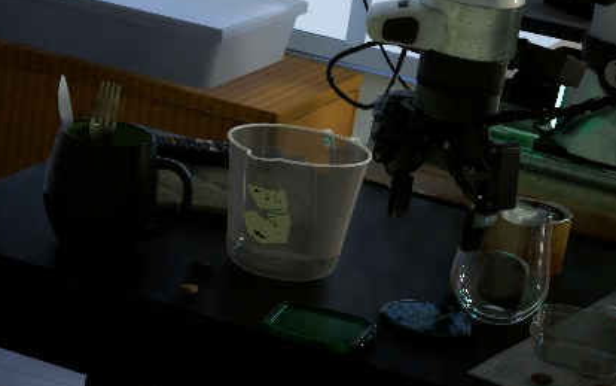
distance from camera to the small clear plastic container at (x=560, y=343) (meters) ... 1.6
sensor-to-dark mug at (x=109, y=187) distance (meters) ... 1.7
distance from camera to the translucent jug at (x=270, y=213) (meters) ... 1.7
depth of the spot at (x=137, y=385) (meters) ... 1.7
